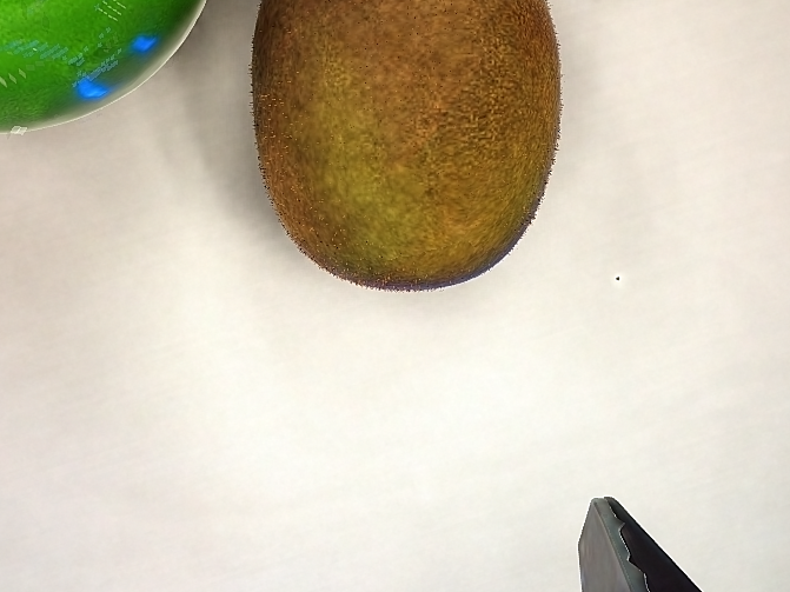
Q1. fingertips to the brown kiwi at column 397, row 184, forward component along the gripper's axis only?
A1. Something like 6.8cm.

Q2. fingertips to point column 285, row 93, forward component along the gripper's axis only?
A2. Something like 8.2cm.

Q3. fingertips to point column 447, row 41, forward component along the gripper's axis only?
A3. Something like 7.8cm.

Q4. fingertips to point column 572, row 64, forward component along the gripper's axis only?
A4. Something like 12.7cm.

